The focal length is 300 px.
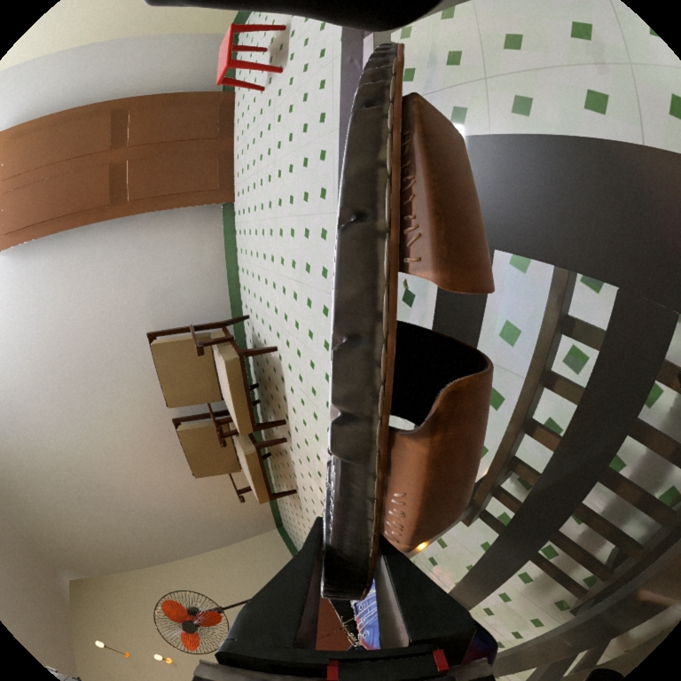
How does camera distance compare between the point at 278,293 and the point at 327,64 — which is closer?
the point at 327,64

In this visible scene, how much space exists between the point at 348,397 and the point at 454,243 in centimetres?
4.1

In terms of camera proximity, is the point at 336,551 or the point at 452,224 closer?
the point at 452,224

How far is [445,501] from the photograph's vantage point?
0.246 ft

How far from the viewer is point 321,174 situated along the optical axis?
996 millimetres

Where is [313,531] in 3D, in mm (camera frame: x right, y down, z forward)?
(-12, 84, 115)

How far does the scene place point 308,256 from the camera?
1.223 metres

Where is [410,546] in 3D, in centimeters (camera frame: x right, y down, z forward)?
(2.2, 6.6, 7.9)

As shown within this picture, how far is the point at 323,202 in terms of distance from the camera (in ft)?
3.377

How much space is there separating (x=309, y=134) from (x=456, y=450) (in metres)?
1.267

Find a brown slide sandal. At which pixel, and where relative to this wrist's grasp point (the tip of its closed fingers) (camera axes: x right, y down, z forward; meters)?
(402, 220), offset (0.008, -0.123, -0.072)

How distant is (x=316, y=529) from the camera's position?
11.7 centimetres

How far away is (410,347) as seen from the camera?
15.3cm

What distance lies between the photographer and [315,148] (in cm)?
99.0

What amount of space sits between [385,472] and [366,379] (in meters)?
0.031

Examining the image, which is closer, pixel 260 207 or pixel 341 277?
pixel 341 277

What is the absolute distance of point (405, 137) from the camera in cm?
5.5
